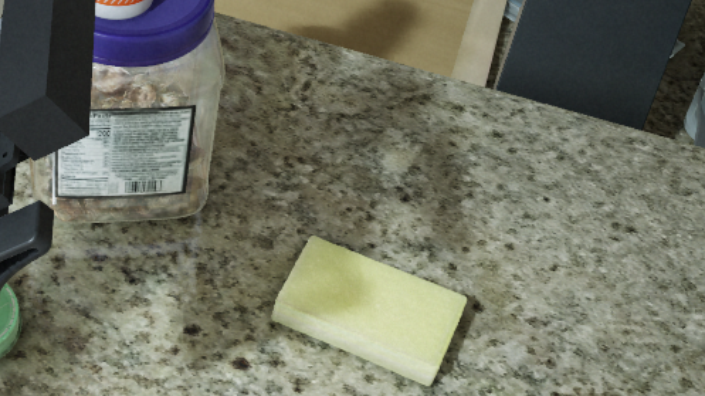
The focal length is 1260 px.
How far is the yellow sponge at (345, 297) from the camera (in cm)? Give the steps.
Actual span: about 11.5 cm
Edge pixels: (289, 274), (449, 342)
Apparent span = sqrt((449 - 289)^2 + (342 - 274)^2) = 174 px
Distance from the camera = focal length * actual span / apparent span = 1260 * 11.5 / 174 = 83.3 cm
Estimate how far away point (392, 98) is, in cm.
101.5
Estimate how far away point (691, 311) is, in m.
0.898
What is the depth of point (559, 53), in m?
1.062
